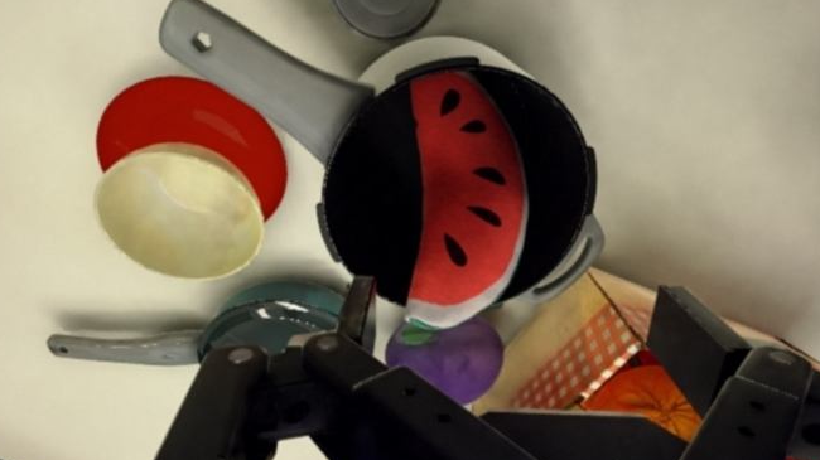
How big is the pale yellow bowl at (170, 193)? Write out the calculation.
Real size: about 8.2 cm
Opposite edges: (125, 157), (239, 270)
Apparent size = sqrt((239 - 125)^2 + (270 - 157)^2) = 161 px
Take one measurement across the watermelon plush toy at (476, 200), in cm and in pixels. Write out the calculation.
Real size: about 4.8 cm
Opposite edges: (422, 199), (528, 202)
Apparent size = sqrt((528 - 422)^2 + (202 - 199)^2) = 106 px
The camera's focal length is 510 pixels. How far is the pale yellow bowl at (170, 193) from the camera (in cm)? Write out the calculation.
Depth = focal length * real size / apparent size = 510 * 8.2 / 161 = 26.0 cm
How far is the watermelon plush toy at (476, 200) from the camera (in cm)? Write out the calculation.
Depth = focal length * real size / apparent size = 510 * 4.8 / 106 = 23.1 cm
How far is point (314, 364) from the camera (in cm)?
11.0
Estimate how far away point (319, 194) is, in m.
0.302
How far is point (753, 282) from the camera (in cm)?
37.7
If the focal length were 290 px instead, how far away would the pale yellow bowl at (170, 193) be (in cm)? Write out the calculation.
Depth = focal length * real size / apparent size = 290 * 8.2 / 161 = 14.8 cm
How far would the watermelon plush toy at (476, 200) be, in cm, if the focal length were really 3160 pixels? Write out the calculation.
Depth = focal length * real size / apparent size = 3160 * 4.8 / 106 = 143.1 cm
